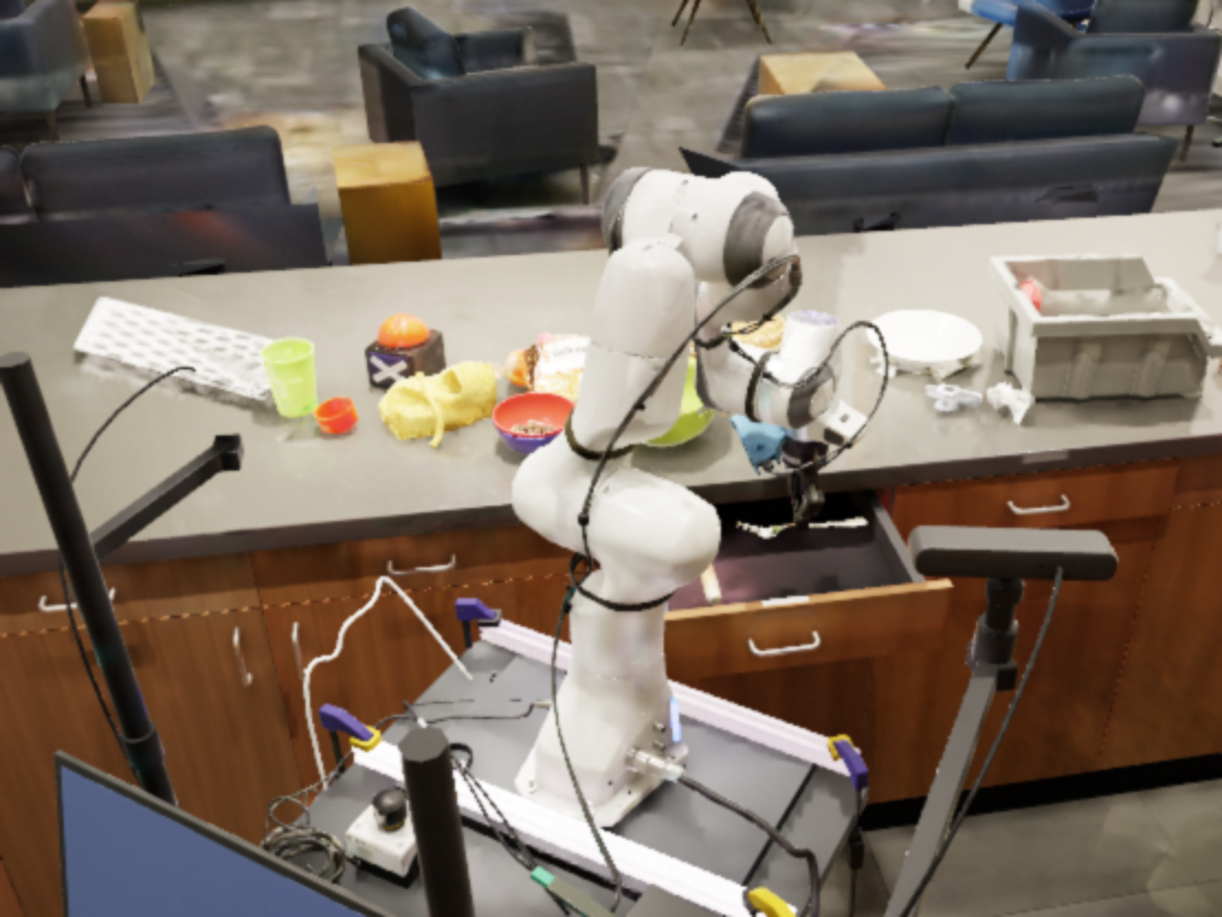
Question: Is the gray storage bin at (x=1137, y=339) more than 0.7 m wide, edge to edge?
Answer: nope

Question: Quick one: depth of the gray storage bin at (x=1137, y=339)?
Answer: 2.15 m

